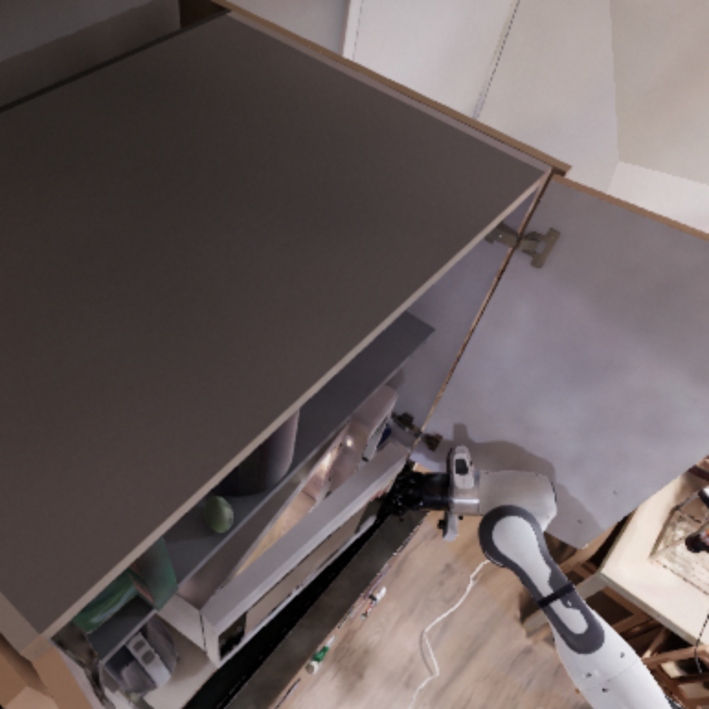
Compute the depth difference, point [647, 651] minus point [166, 562]. Round it. Don't use digits.
=> One hundred eighty-two centimetres
So how far away from us is point [417, 498] in this picture? Round it. Don't use digits.
=> One hundred twelve centimetres
Depth to point [485, 287], please. Round it. Don't use digits.
=> Ninety-seven centimetres
Work out how far point [149, 623] is from the camera's viewpoint. Round it. Don't use digits.
=> Eighty-four centimetres
